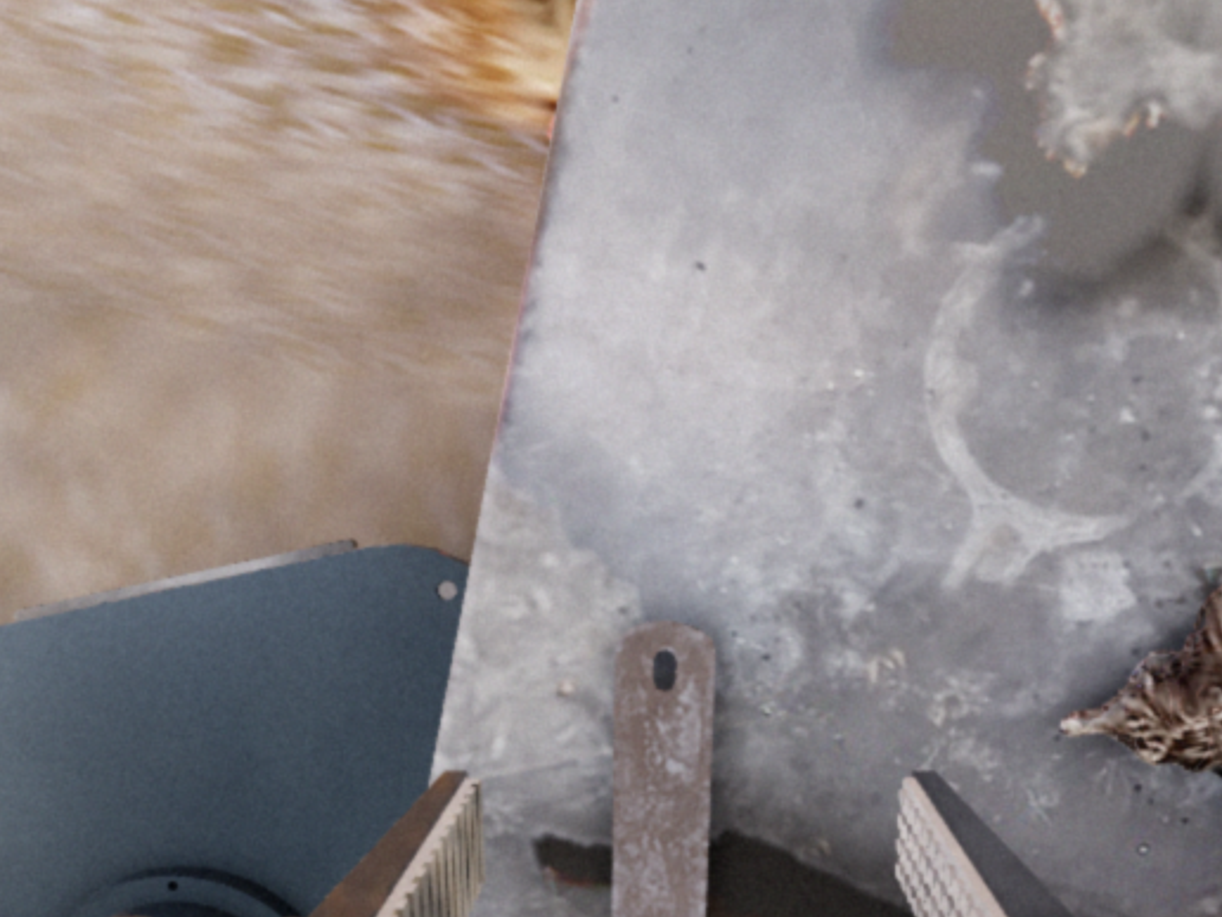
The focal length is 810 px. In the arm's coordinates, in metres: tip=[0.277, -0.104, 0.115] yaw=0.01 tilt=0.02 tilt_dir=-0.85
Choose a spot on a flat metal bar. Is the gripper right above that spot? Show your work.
Flat metal bar: at (650, 783)
Spot straight below the gripper: (687, 744)
Gap right in the image ≈ -0.009 m
Gap up in the image ≈ -0.010 m
Image right, in the arm's axes = (cos(yaw), sin(yaw)) = (cos(0.01), sin(0.01)) = (1.000, 0.010)
Image up, in the arm's axes = (-sin(yaw), cos(yaw)) = (-0.010, 1.000)
Move = gap right * image right + gap up * image up = -0.009 * (1.000, 0.010) + (-0.010) * (-0.010, 1.000) = (-0.009, -0.010) m
Goal = tip + move = (0.277, -0.104) + (-0.009, -0.010) = (0.268, -0.114) m
Length of the move = sqrt((-0.009)^2 + (-0.010)^2) = 0.013 m
Lined up (within 0.02 m)? 0.013 < 0.02, so yes
